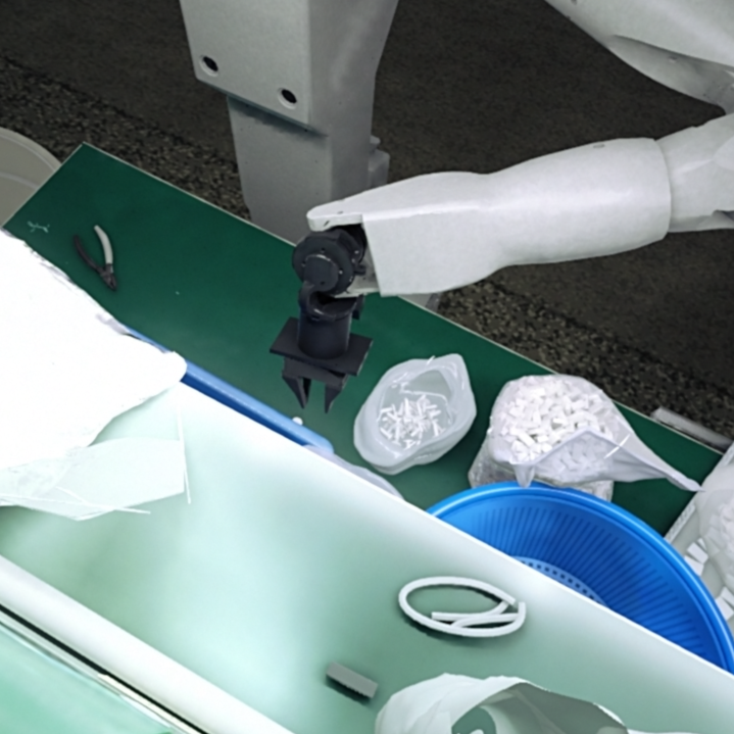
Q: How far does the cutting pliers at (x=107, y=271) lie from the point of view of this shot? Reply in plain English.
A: Depth: 106.5 cm.
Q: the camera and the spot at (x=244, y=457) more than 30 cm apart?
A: Yes.
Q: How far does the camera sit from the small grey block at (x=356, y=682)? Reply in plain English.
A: Its depth is about 47.5 cm.
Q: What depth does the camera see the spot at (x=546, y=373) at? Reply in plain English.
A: About 103.6 cm from the camera.
